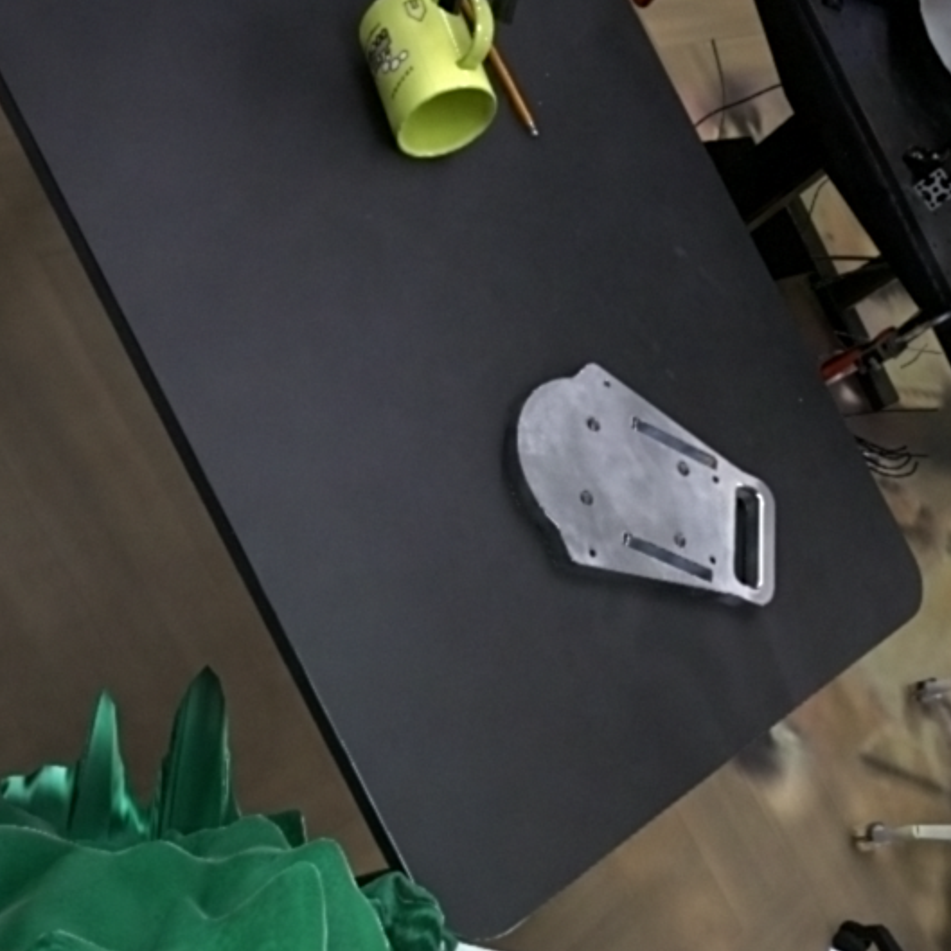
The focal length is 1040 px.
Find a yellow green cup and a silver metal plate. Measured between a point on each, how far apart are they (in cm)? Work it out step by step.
Yellow green cup: at (419, 51), depth ≈ 79.9 cm
Silver metal plate: at (606, 466), depth ≈ 85.9 cm
Difference in the image plane ≈ 34.4 cm
Depth difference = 85.9 - 79.9 = 6.0 cm
Straight-line distance = sqrt(difference in the image plane^2 + depth difference^2) = sqrt(34.4^2 + 6.0^2) = 34.9 cm
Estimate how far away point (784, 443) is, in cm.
103.0
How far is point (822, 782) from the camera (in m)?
2.060
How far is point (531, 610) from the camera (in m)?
0.803
